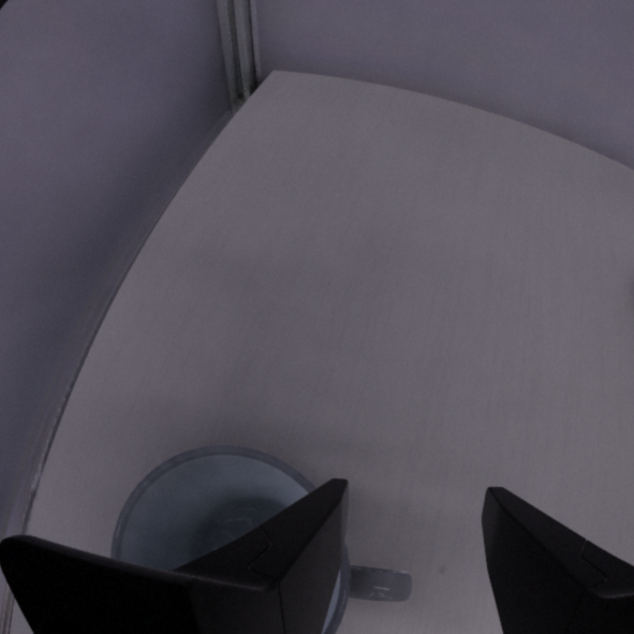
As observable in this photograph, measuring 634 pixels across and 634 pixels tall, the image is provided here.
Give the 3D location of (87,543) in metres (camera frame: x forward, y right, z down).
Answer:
(0.210, -0.145, 0.125)

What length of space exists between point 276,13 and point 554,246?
38.1 cm

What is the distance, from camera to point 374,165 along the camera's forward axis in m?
0.353

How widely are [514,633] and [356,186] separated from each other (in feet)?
1.068

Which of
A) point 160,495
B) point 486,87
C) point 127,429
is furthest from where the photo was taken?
point 486,87

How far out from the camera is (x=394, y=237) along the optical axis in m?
0.311

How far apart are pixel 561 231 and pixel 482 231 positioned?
0.248 ft

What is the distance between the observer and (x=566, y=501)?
210 mm

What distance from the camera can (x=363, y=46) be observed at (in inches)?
16.31

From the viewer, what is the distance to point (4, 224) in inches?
9.62

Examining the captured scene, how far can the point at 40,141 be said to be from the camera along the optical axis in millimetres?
253

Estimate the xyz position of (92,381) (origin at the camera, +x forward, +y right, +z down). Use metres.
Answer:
(0.263, -0.152, 0.036)

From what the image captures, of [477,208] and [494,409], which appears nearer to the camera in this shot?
[494,409]

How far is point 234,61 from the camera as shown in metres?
0.442

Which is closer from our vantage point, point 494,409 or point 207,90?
point 494,409

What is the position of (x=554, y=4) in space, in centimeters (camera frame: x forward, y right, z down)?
(29.5, 19.8, -31.2)

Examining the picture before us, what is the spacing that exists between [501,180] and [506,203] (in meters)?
0.029

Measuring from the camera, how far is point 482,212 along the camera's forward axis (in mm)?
325

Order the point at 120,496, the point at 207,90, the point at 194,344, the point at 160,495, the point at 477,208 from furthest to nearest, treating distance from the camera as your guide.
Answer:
the point at 207,90
the point at 477,208
the point at 194,344
the point at 120,496
the point at 160,495

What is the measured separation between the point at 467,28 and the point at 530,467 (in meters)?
0.410

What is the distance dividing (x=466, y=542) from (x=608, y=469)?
11.1cm

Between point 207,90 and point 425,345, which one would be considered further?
point 207,90

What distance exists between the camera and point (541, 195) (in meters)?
0.340
